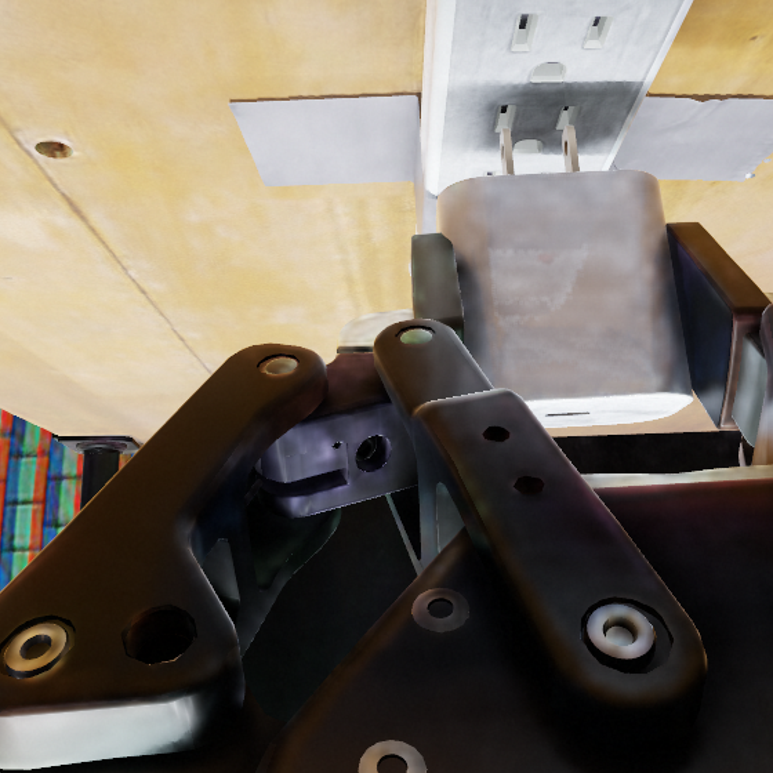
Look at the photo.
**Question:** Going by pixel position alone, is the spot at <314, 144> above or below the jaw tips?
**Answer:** Above.

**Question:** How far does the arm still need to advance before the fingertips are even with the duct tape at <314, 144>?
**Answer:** 0.080 m.

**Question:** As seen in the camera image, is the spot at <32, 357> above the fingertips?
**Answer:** No.

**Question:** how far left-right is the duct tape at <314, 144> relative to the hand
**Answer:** 0.051 m left.

